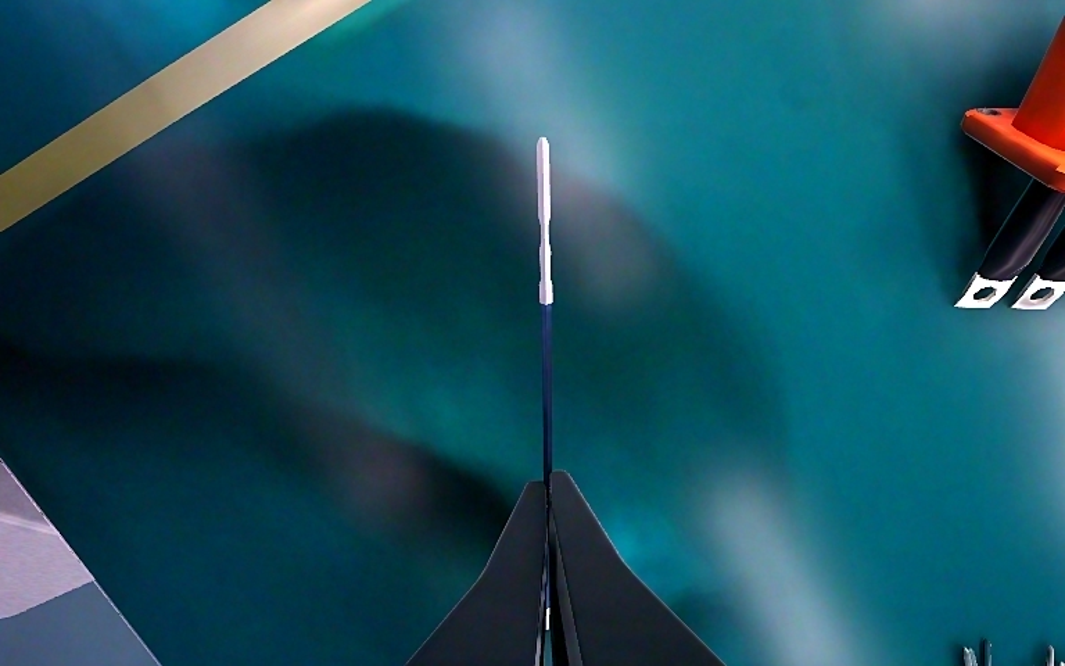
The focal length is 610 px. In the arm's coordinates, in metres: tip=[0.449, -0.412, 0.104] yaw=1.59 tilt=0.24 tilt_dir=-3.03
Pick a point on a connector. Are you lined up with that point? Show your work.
Connector: at (1036, 136)
Going straight down, the gripper lands at: (548, 407)
Error right in the picture: about 0.093 m
Error up in the picture: about 0.064 m
Picture right, in the arm's axes = (cos(yaw), sin(yaw)) = (cos(1.59), sin(1.59)) = (-0.019, 1.000)
Picture up, in the arm's axes = (-sin(yaw), cos(yaw)) = (-1.000, -0.019)
Move = error right * picture right + error up * picture up = 0.093 * (-0.019, 1.000) + 0.064 * (-1.000, -0.019) = (-0.066, 0.092) m
New position = tip + move = (0.449, -0.412) + (-0.066, 0.092) = (0.383, -0.320) m
Length of the move = sqrt((-0.066)^2 + 0.092^2) = 0.113 m
Lined up (within 0.02 m)? 0.113 >= 0.02, so no
